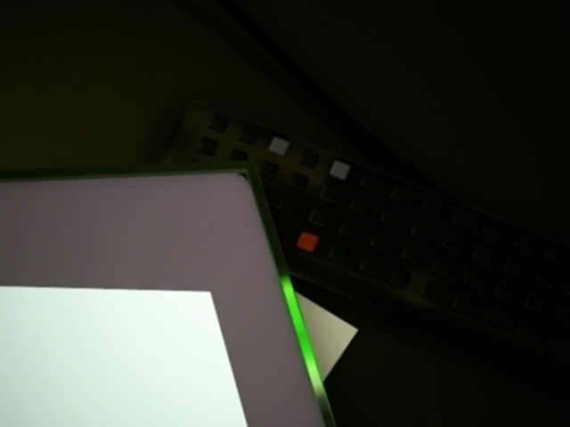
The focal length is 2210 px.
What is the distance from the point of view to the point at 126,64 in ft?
2.524

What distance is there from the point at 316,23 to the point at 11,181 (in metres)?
0.152

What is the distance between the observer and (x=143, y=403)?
0.656 metres

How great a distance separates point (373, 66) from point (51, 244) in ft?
0.517

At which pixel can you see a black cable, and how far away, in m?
(327, 105), 0.756 m

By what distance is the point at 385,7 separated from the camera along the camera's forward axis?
785 millimetres

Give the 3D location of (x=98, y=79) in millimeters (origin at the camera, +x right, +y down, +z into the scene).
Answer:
(-65, -46, 766)

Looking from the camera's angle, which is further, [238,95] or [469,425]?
[238,95]

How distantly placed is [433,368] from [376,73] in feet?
0.367

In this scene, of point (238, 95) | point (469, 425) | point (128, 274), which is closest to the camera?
point (128, 274)

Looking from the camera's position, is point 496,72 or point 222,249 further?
point 496,72

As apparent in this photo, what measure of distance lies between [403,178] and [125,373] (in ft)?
0.474

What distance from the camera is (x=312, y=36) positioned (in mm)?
779

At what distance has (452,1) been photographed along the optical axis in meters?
0.788

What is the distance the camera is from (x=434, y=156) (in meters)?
0.761

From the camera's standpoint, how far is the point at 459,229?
730 millimetres

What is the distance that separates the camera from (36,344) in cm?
65.4

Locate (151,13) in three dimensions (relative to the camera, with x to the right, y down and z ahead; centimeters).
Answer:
(-4.7, -7.0, 77.9)
